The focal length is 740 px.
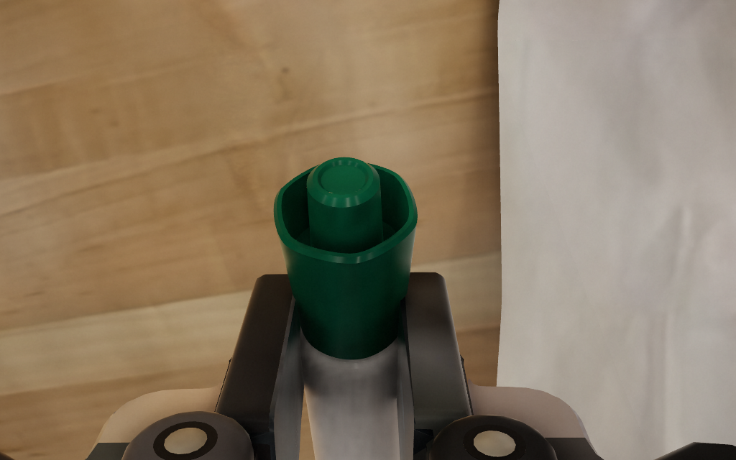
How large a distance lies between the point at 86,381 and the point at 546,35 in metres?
0.197

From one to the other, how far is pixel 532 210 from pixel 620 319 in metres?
0.046

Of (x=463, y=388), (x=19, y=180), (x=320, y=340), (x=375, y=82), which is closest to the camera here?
(x=463, y=388)

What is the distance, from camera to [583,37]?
0.641ft

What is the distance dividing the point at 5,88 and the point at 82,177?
1.35 inches

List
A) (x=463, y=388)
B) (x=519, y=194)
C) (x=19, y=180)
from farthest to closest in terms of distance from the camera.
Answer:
1. (x=19, y=180)
2. (x=519, y=194)
3. (x=463, y=388)

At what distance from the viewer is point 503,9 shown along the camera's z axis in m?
0.192

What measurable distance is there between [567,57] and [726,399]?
112mm

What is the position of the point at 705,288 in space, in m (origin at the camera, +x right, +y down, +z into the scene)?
(0.100, 0.017, 0.220)

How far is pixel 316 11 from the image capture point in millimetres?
208

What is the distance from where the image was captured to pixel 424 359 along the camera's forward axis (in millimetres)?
88

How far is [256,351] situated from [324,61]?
0.459ft

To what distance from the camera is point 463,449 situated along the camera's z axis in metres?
0.069

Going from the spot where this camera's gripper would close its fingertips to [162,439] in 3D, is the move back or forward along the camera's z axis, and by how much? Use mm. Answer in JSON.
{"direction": "back", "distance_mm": 46}

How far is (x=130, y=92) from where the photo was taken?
0.729ft

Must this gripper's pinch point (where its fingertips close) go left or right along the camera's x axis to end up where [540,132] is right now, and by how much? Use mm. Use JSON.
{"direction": "right", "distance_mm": 48}

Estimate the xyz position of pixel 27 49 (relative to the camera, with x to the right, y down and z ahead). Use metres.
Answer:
(-0.101, -0.053, 0.219)

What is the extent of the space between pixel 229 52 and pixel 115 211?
0.066m

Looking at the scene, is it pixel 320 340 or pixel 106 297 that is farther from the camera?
pixel 106 297

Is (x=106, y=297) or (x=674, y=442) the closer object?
(x=674, y=442)

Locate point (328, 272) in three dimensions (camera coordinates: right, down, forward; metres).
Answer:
(-0.005, 0.005, 0.090)

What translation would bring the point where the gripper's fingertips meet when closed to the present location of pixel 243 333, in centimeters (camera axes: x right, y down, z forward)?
(-1.3, -0.3, -2.2)

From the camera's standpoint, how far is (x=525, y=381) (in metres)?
0.198

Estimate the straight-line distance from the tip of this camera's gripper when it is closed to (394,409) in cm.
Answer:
1.5

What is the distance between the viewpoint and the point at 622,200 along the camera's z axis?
20.5cm

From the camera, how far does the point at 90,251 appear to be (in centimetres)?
24.6

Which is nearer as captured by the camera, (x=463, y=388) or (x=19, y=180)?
(x=463, y=388)
